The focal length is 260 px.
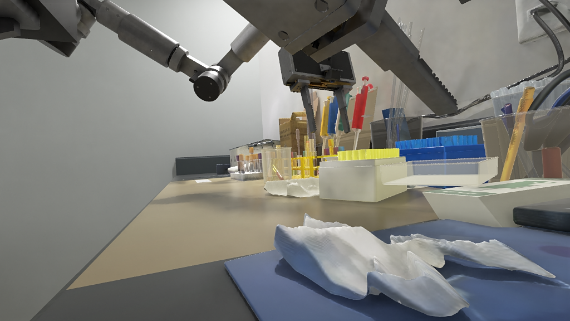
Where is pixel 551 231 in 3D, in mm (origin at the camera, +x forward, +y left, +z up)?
(170, -173, -46)

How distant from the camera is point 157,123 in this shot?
5.699 feet

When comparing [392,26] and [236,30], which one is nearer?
[392,26]

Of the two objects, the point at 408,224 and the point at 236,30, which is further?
the point at 236,30

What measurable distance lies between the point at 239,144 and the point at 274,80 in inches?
21.25

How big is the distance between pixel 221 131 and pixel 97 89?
0.79 m

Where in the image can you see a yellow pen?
(527, 102)

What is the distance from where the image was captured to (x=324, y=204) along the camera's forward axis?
0.33m

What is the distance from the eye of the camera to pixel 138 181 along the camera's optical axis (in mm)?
1690

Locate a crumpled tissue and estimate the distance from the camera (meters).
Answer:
(349,254), 0.124 meters

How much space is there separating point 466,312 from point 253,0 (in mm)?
140

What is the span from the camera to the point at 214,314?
0.340 ft

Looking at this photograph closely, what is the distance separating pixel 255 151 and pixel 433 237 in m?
1.07

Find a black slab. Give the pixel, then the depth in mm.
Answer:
[554, 214], 168 mm

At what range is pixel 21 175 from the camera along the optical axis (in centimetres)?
148.3

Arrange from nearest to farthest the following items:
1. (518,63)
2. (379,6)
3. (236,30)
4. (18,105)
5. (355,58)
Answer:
1. (379,6)
2. (518,63)
3. (355,58)
4. (18,105)
5. (236,30)

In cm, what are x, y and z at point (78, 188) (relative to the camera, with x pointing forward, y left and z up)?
(157.6, 124.4, -16.6)

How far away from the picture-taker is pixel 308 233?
0.14 metres

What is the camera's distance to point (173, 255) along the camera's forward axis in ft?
0.57

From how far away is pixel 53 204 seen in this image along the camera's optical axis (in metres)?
1.53
